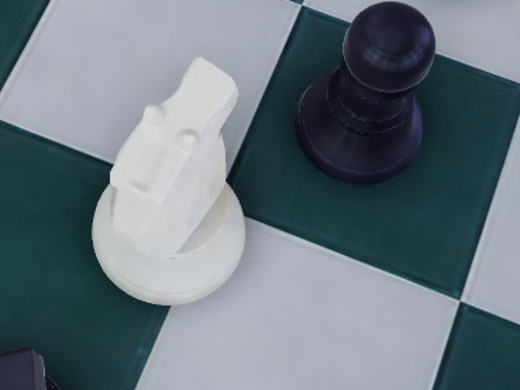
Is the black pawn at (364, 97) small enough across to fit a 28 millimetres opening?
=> Yes.
